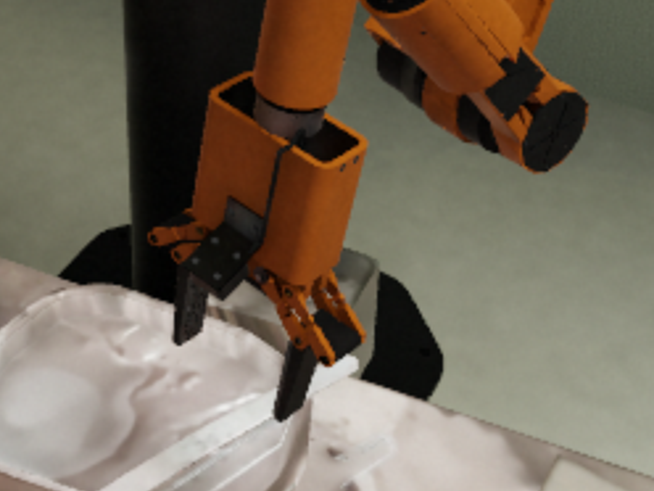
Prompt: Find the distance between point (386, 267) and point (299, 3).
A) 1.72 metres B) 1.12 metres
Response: A)

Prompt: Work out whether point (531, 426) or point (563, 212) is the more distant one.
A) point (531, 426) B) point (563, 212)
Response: B)

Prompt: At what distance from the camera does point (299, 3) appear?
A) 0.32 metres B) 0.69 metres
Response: B)

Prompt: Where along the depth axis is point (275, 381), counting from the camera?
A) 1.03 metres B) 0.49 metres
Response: A)

